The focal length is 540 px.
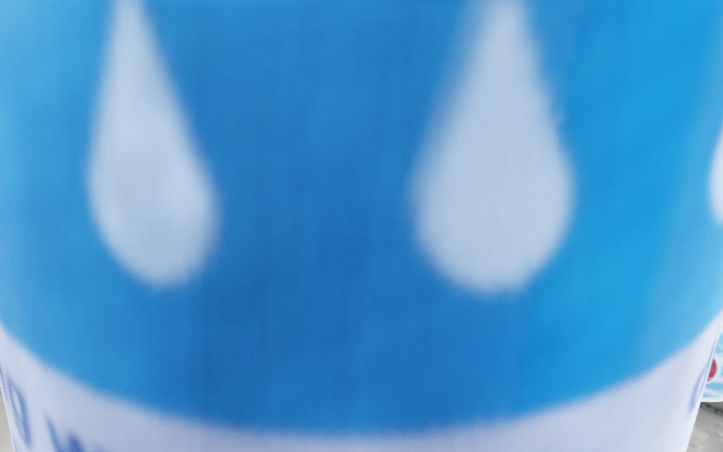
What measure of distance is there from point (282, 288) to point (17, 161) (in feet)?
0.07

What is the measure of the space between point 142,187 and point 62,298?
0.01 meters

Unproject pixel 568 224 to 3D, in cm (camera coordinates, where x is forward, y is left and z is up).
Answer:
(3.1, -1.2, 0.0)

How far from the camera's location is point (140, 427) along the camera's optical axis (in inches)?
1.43

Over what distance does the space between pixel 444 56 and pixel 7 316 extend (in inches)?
1.52

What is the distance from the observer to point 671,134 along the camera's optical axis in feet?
0.10

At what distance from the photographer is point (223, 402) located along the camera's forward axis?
0.03m

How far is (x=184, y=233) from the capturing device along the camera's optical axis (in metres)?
0.03

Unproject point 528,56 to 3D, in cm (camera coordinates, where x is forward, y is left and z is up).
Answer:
(2.7, -0.8, 0.9)

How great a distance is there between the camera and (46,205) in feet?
0.11

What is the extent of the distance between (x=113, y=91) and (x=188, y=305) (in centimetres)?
1.3

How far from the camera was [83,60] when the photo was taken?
3.0cm

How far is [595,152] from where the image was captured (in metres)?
0.03

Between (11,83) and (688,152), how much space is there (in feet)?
0.14

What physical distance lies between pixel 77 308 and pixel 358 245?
20mm

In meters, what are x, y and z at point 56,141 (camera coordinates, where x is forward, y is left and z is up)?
(0.032, 0.018, 0.005)

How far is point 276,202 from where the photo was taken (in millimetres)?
29

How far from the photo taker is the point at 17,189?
0.118ft
